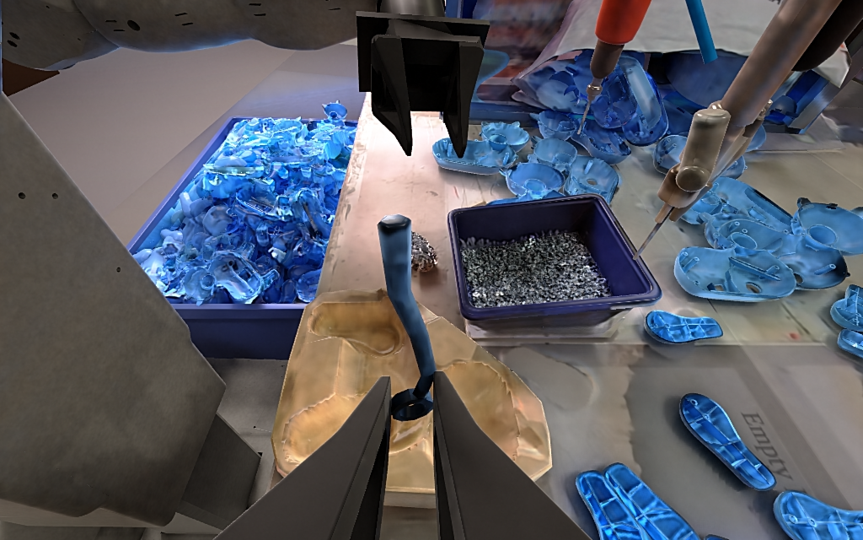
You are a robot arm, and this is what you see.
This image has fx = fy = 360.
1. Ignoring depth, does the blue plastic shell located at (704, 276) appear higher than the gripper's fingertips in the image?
Yes.
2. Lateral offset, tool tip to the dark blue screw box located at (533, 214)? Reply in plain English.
It's 12.2cm to the right.
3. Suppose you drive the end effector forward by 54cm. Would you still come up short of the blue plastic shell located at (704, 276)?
No
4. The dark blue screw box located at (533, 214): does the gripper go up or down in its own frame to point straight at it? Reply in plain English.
Go down.
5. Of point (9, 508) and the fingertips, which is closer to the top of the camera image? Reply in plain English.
The fingertips are nearer the top of the camera image than point (9, 508).
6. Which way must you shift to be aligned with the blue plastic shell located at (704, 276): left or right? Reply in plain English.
I'm going with right.
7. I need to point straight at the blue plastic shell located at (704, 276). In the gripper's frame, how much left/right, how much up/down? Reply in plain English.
Go 32.1cm to the right and 10.1cm down.
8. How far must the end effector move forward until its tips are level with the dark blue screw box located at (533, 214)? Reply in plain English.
29.1cm forward.
